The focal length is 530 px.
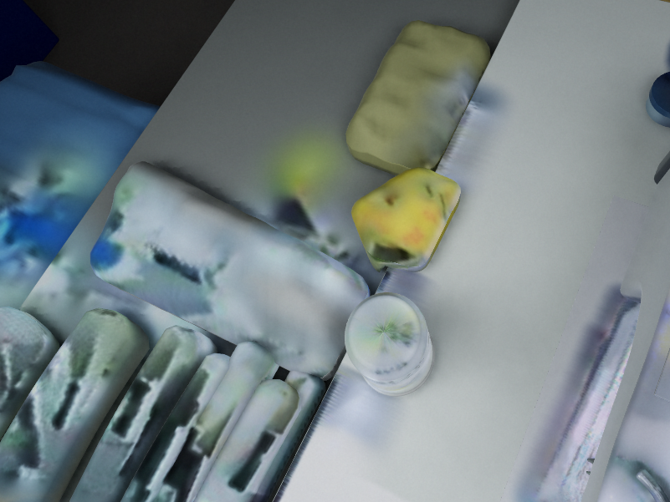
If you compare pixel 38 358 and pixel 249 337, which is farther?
pixel 38 358

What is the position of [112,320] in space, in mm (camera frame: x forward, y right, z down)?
(752, -309, 96)

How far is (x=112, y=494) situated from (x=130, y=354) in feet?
0.580

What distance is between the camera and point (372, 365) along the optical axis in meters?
0.525

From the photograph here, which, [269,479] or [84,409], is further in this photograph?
[84,409]

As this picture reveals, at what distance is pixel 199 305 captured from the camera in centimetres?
72.8

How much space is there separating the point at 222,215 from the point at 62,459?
0.378m

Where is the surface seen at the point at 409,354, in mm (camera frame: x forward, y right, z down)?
(522, 74, 103)

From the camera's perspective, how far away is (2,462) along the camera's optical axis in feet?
2.315

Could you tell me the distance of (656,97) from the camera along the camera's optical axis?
2.272 ft

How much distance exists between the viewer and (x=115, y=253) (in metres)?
0.778

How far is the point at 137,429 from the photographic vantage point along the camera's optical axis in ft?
2.164

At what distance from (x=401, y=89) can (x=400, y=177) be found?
16.7cm

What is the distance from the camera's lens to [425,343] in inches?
21.09

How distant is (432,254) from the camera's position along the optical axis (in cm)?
69.8

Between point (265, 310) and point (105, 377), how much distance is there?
236 millimetres

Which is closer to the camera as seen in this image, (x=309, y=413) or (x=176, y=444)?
(x=176, y=444)
